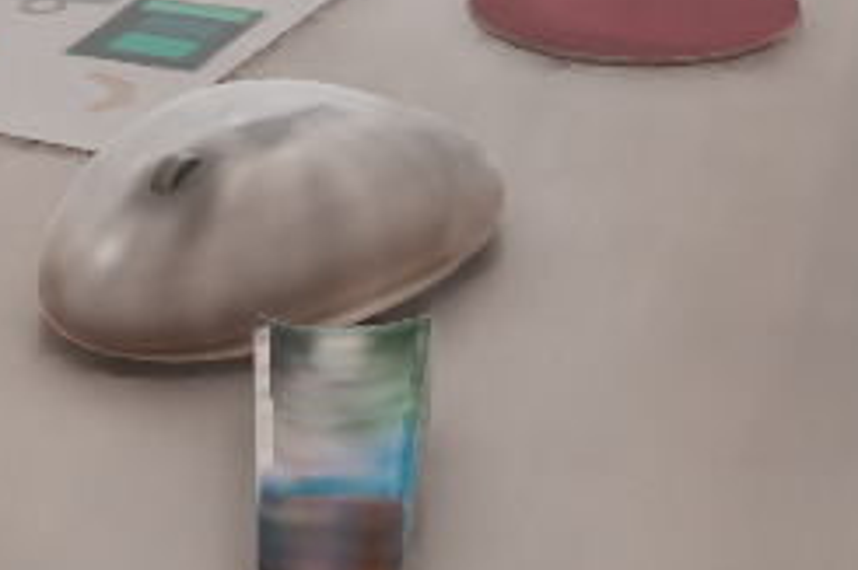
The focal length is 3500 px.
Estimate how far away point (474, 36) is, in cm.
94.9
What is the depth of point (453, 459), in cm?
72.0
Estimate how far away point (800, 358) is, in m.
0.760
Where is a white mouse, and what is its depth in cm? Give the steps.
Location: (379, 211)
Endpoints: (52, 220), (497, 220)
Apparent size = 497 - 52 = 445 px
Real size ≈ 10.5 cm
Distance from the camera = focal length · real size / apparent size = 3500 · 10.5 / 445 = 82.6 cm
